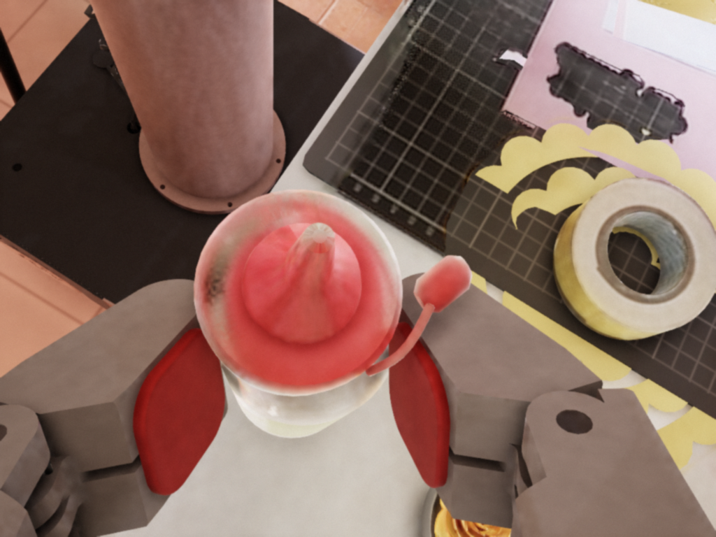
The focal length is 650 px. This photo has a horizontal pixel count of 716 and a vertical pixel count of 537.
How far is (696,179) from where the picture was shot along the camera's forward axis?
0.337 metres

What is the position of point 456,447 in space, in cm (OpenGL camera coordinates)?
(1.9, -3.5, -12.7)

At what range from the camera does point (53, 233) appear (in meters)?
0.817

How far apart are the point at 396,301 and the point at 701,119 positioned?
0.291 m

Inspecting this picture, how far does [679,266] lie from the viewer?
0.304 meters

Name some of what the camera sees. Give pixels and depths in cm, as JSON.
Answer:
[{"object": "white paper sheet", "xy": [685, 45], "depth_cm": 35.8}, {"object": "yellow spiral paper flower", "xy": [522, 159], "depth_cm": 32.8}, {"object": "pink paper sheet", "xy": [530, 88], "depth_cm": 33.9}, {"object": "tape roll", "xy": [690, 270], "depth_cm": 29.7}]

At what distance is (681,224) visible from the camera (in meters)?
0.303

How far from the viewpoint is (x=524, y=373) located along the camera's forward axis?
124 mm

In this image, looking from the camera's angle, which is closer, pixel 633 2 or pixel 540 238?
pixel 540 238

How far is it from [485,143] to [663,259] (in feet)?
0.341

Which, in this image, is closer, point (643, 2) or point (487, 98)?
point (487, 98)

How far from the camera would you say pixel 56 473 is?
0.393 feet

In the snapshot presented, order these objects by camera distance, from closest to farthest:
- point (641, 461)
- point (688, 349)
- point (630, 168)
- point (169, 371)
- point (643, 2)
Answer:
point (641, 461)
point (169, 371)
point (688, 349)
point (630, 168)
point (643, 2)

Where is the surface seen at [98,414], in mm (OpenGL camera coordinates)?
(-48, -27, -121)

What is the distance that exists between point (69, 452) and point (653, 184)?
10.86 inches

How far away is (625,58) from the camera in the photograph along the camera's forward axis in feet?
1.154

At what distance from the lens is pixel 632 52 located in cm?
35.3

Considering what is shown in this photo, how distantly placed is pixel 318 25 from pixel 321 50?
0.136 ft
